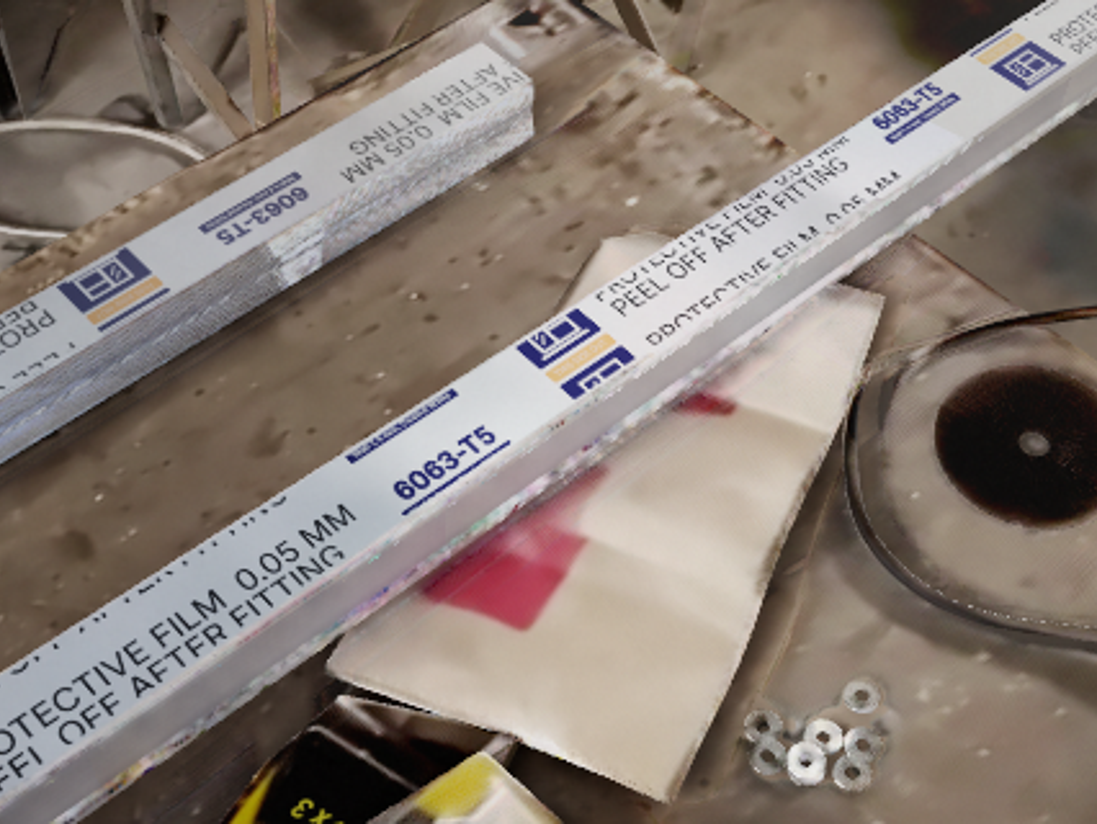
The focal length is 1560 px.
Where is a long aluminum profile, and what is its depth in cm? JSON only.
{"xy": [160, 688], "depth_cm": 63.1}
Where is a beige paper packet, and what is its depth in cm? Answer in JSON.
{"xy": [642, 614], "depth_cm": 73.2}
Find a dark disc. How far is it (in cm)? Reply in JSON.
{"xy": [1082, 444], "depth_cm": 81.1}
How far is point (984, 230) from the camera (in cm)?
206.7
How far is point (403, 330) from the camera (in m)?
0.850
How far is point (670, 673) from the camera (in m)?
0.714
